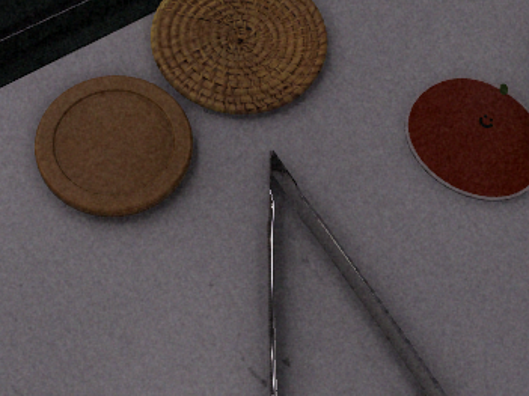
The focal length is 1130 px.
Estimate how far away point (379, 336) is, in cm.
62.1
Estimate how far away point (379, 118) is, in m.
0.689
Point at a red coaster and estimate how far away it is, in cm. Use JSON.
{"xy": [467, 151], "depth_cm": 68.1}
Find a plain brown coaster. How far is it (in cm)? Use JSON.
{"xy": [137, 133], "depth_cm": 66.0}
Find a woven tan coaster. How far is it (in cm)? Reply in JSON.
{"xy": [207, 20], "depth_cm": 70.4}
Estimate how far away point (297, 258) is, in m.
0.639
